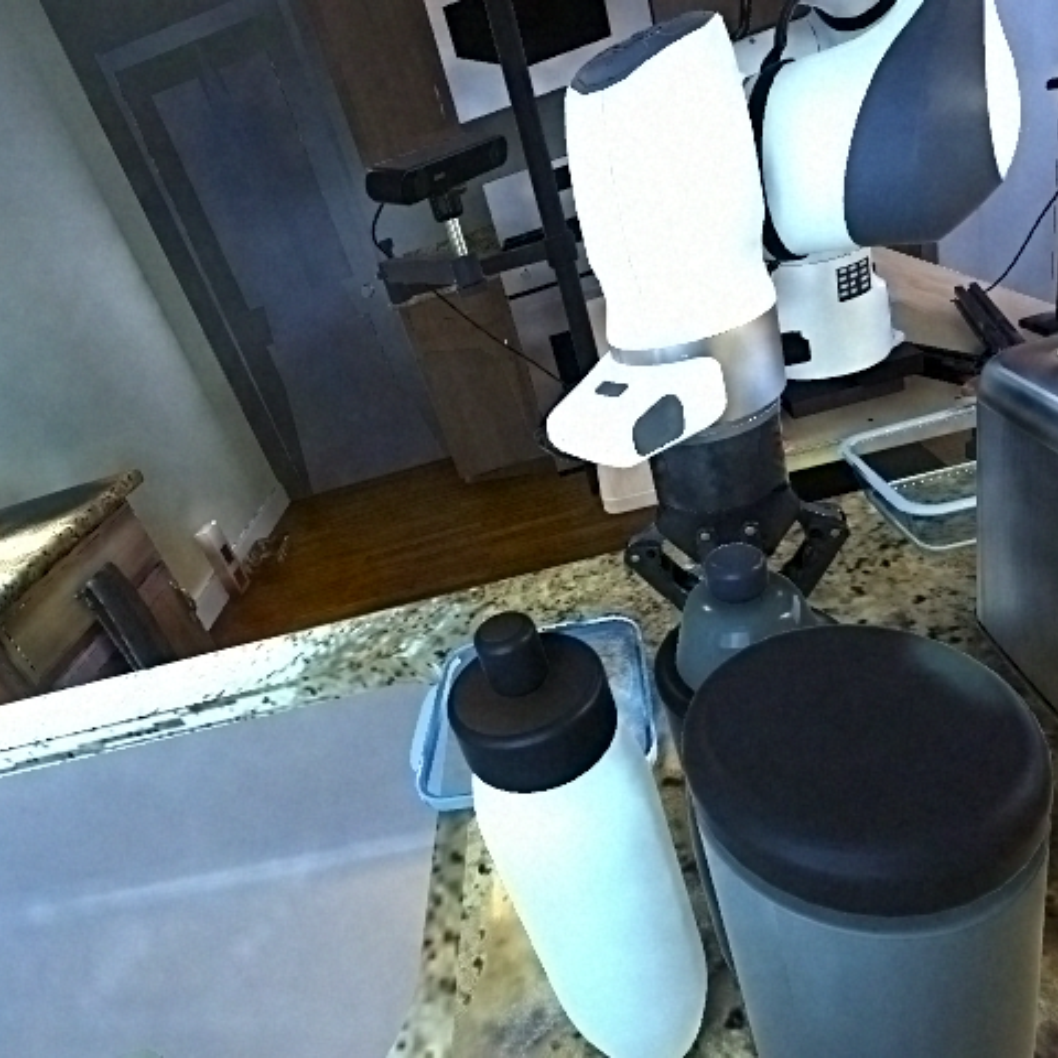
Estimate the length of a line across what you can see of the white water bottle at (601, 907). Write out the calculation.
True size: about 6.4 cm
Edge pixels: (529, 937), (681, 874)
Size in the image = sqrt((681 - 529)^2 + (937 - 874)^2) = 165 px
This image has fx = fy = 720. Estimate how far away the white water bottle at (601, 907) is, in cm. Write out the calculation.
Distance = focal length * true size / size in the image = 720 * 6.4 / 165 = 27.9 cm
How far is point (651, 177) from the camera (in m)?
0.313
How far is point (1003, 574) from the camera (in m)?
0.414
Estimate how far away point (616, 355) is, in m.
0.380
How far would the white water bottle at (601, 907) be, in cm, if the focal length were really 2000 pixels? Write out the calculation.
Distance = focal length * true size / size in the image = 2000 * 6.4 / 165 = 77.6 cm
